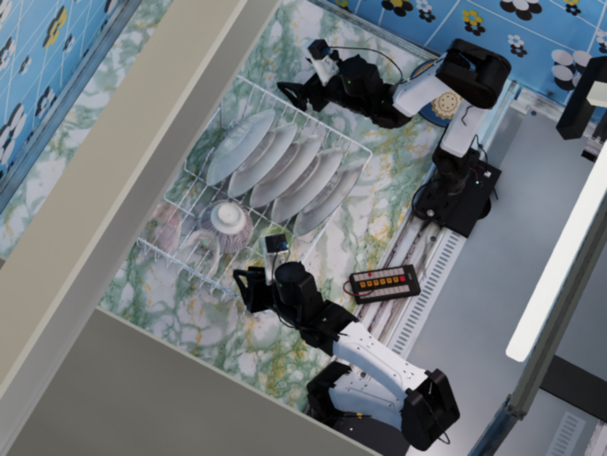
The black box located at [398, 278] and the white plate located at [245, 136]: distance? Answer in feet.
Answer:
It's about 1.4 ft.
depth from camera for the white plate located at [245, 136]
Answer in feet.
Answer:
About 14.3 ft from the camera.
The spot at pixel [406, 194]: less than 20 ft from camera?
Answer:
yes
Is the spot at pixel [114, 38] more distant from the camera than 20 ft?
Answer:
no
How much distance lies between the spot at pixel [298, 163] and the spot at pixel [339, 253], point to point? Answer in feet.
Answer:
My estimate is 0.7 ft.
